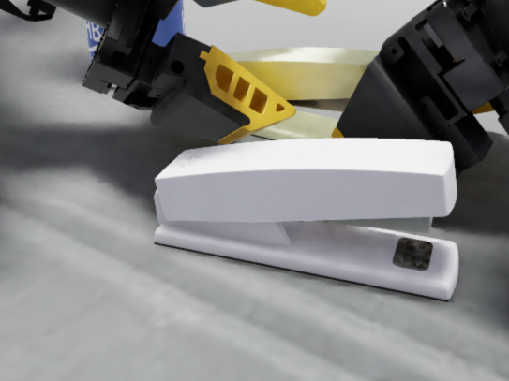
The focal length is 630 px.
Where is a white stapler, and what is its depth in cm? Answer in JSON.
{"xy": [237, 217], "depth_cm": 24.0}
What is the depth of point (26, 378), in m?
0.194
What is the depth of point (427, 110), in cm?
25.8
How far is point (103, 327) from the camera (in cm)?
21.4
